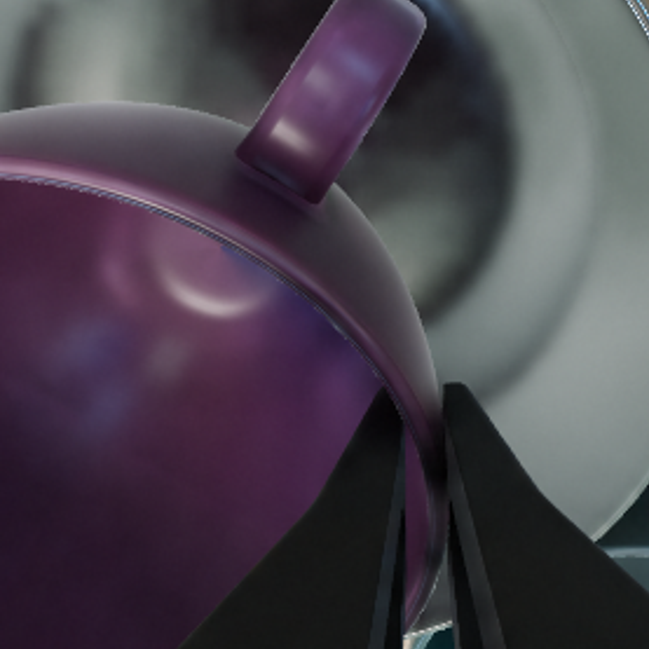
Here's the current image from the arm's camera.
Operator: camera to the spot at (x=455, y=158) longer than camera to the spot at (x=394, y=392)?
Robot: yes
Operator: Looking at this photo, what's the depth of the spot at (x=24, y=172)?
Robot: around 8.3 centimeters
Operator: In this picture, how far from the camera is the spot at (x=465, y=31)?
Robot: around 15.3 centimeters
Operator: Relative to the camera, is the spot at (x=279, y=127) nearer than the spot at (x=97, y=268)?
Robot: yes
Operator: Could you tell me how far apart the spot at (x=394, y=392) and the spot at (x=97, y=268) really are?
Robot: around 9.2 centimeters
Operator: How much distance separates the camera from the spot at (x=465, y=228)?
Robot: around 18.3 centimeters
